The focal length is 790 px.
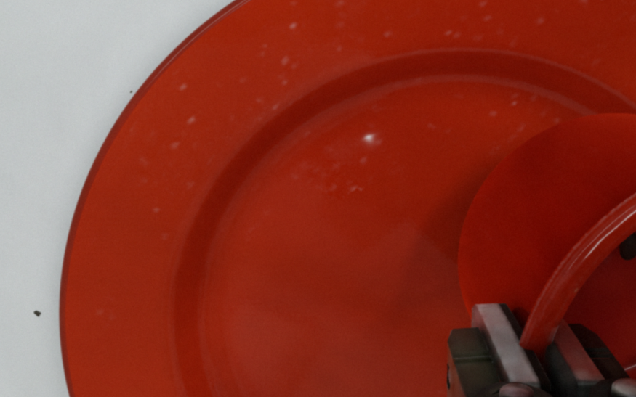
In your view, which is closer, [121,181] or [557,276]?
[557,276]

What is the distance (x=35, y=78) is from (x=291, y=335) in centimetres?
12.6

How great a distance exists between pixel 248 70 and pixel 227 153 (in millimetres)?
28

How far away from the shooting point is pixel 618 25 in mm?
237

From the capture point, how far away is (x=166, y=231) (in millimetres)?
255

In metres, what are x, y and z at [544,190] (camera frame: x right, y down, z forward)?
(0.050, -0.002, 0.175)

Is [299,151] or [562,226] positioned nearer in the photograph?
[562,226]

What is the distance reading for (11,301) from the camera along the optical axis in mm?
290

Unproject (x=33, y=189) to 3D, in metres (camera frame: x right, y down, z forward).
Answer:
(-0.101, -0.003, 0.279)

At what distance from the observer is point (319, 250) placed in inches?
10.70

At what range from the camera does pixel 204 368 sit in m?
0.28

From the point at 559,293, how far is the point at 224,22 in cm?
13.5

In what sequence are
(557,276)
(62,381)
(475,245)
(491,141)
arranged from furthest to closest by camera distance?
1. (62,381)
2. (491,141)
3. (475,245)
4. (557,276)

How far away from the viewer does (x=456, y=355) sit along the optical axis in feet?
0.48

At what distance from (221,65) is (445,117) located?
77 mm

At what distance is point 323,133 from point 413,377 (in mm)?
94

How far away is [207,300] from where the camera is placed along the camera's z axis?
278mm

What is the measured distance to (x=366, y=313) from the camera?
0.905 feet

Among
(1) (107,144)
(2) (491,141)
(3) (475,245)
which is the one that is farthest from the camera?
(2) (491,141)

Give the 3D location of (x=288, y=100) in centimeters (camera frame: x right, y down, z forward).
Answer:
(-0.9, -3.1, 24.7)

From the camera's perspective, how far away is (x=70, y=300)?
25.4 cm

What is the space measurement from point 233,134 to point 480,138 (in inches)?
3.22

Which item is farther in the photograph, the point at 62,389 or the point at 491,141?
the point at 62,389
